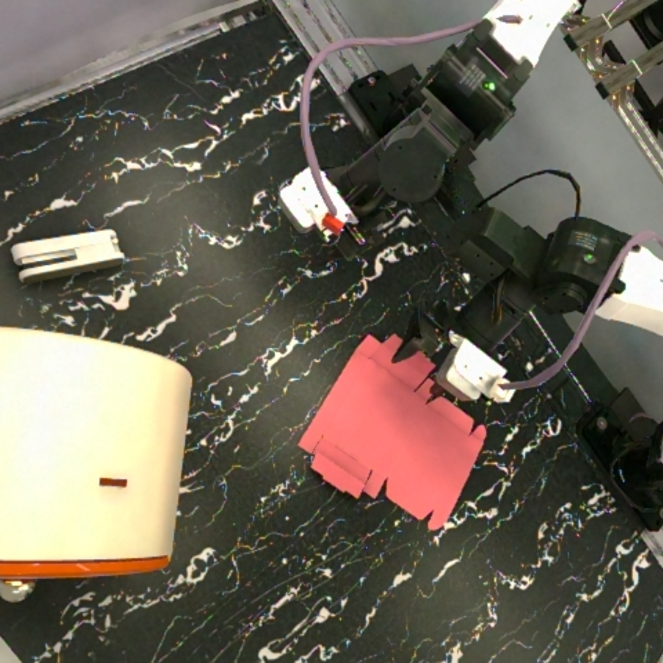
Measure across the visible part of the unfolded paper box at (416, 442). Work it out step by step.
Physical size ≈ 22.8 cm
Opposite edges: (331, 390), (469, 474)
Size in the image = sqrt((469 - 331)^2 + (474 - 390)^2) = 162 px
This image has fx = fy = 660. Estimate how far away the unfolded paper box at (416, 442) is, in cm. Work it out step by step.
Distance = focal length * physical size / size in the image = 660 * 22.8 / 162 = 92.9 cm
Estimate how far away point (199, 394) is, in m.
0.786
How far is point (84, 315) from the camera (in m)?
0.751
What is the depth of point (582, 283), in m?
0.613
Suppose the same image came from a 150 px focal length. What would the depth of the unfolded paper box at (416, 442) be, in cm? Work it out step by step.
Distance = focal length * physical size / size in the image = 150 * 22.8 / 162 = 21.1 cm
